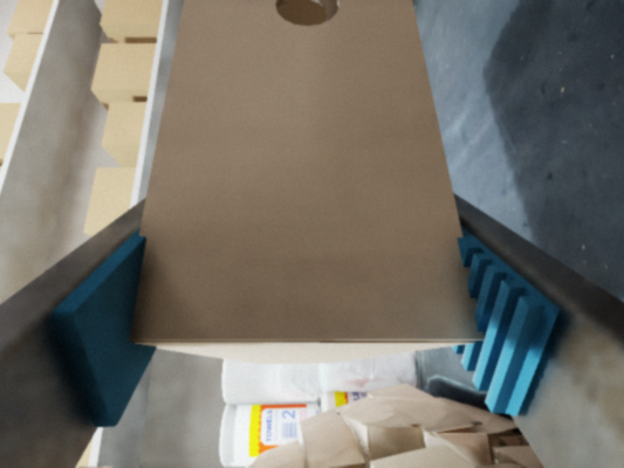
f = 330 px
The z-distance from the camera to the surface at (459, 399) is 0.489m.
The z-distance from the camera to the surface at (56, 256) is 1.085m.
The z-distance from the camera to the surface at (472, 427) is 0.375m.
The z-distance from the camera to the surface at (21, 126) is 0.976m.
